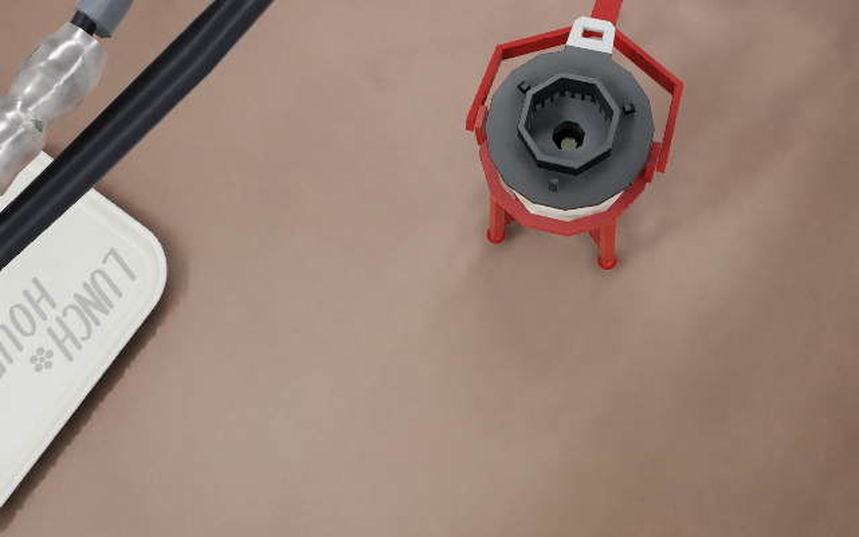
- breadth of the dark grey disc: 7.9 centimetres
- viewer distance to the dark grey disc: 50.9 centimetres
